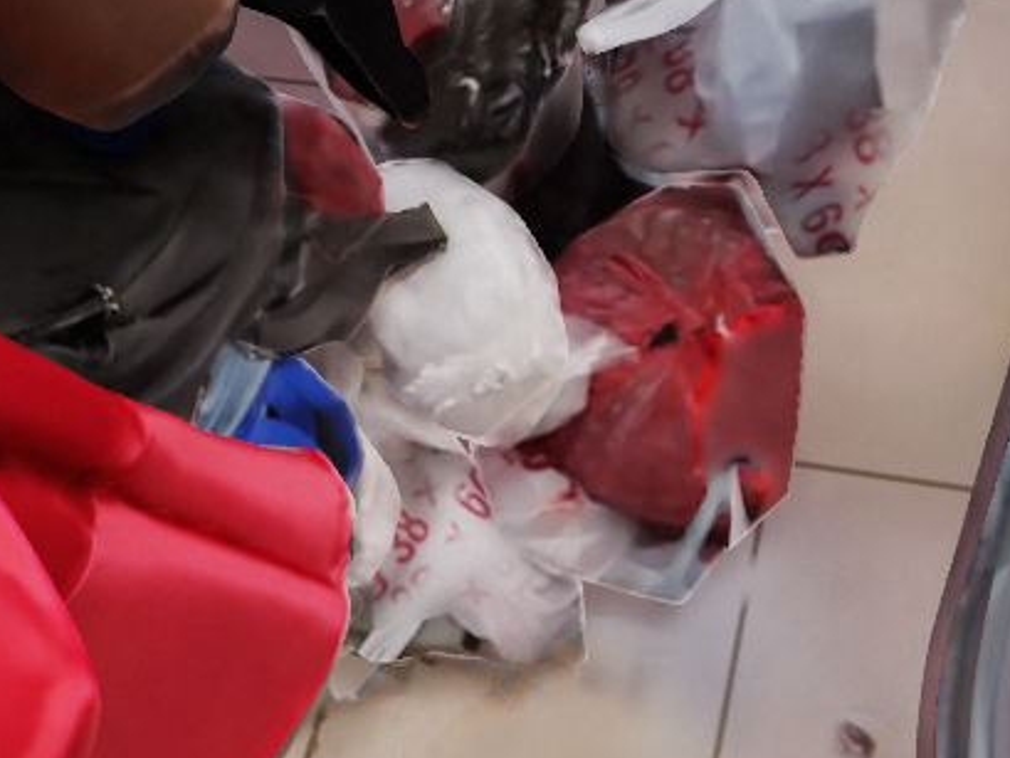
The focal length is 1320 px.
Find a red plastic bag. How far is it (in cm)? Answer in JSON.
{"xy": [658, 418], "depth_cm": 106.1}
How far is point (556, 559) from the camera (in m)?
1.094
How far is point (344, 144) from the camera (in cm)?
91.5
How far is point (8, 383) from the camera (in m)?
0.335
